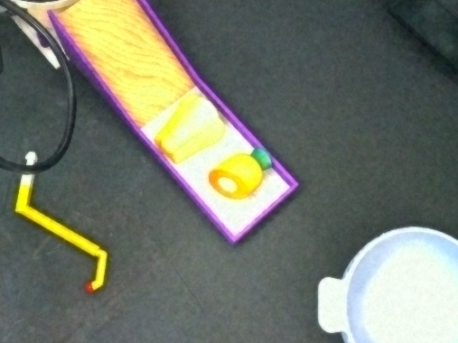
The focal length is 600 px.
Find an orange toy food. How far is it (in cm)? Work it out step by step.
Location: (250, 168)
Opposite edges: (217, 192), (268, 154)
Size in pixels = sqrt((268 - 217)^2 + (192 - 154)^2) = 64 px
Physical size ≈ 5.3 cm
Distance from the camera = focal length * physical size / size in pixels = 600 * 5.3 / 64 = 49.7 cm
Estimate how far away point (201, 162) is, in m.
0.52
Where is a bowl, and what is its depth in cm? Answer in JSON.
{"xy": [446, 322], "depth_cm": 48.1}
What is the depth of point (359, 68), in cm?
56.5
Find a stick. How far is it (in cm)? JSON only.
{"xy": [23, 191], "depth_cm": 49.4}
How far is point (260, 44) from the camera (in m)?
0.57
